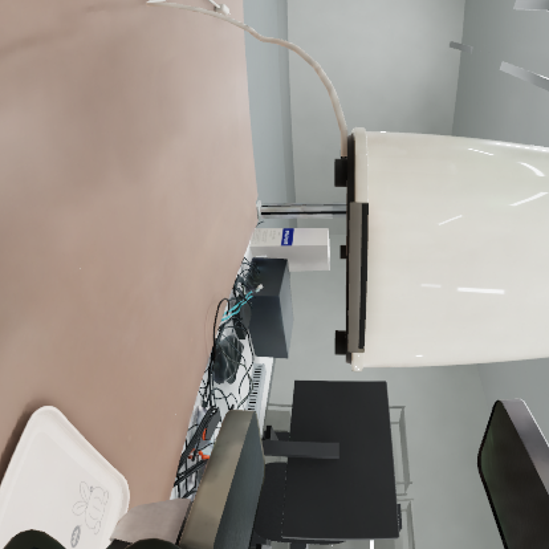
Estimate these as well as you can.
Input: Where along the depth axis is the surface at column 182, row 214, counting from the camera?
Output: It's 68.4 cm away.
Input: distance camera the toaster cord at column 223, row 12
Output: It's 72.3 cm away.
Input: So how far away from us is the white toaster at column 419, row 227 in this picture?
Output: 15.5 cm from the camera.
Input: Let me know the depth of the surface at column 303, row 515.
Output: Depth: 100.5 cm.
